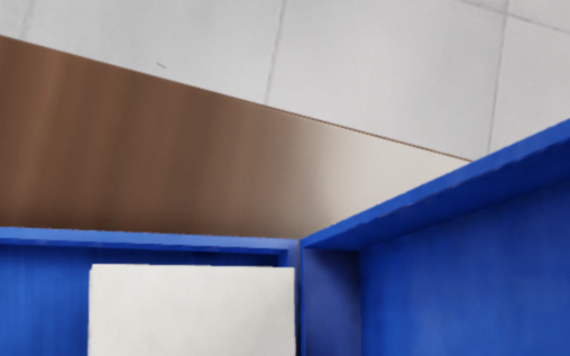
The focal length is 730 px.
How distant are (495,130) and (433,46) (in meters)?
0.180

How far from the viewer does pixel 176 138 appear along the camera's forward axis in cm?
21.0

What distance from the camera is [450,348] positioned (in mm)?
155

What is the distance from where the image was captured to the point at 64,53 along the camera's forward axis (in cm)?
20.6

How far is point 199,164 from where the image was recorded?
0.689 feet

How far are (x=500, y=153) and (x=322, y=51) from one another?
1.166m

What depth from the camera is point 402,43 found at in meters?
1.314

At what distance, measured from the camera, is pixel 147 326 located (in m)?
0.156

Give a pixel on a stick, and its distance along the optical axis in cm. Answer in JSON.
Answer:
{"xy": [150, 335], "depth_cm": 15.6}

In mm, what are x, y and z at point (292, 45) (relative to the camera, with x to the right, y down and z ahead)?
(9, -217, 1251)

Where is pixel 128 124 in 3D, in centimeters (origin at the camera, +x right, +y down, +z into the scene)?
(-4.4, -1.5, 20.7)

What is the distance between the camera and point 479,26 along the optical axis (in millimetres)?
1368

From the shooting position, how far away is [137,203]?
0.202 metres

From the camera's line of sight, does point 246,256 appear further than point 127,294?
Yes

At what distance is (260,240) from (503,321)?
74 mm

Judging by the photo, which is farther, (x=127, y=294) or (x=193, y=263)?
(x=193, y=263)

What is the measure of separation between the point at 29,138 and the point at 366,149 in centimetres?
9.9
